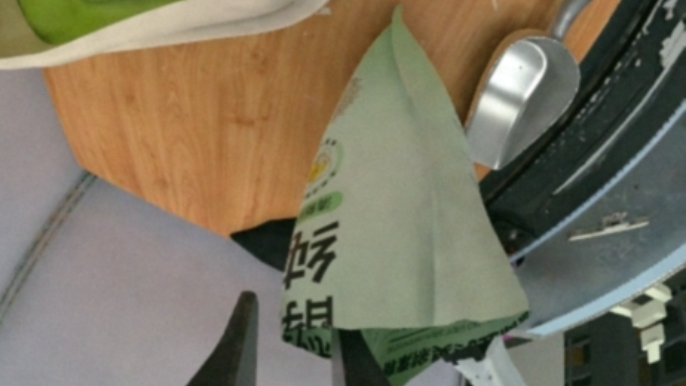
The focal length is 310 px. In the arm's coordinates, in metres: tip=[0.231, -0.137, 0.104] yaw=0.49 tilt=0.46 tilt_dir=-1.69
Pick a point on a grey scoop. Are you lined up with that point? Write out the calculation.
Grey scoop: at (504, 119)
Where the gripper would land: (350, 125)
Error right in the picture: about 0.140 m
Error up in the picture: about -0.012 m
Picture right, in the arm's axes = (cos(yaw), sin(yaw)) = (cos(0.49), sin(0.49)) = (0.882, 0.471)
Picture up, in the arm's axes = (-sin(yaw), cos(yaw)) = (-0.471, 0.882)
Move = error right * picture right + error up * picture up = 0.140 * (0.882, 0.471) + (-0.012) * (-0.471, 0.882) = (0.129, 0.055) m
Target = tip + move = (0.231, -0.137) + (0.129, 0.055) = (0.360, -0.082) m
Distance to move = sqrt(0.129^2 + 0.055^2) = 0.140 m
Lined up (within 0.02 m)? 0.140 >= 0.02, so no
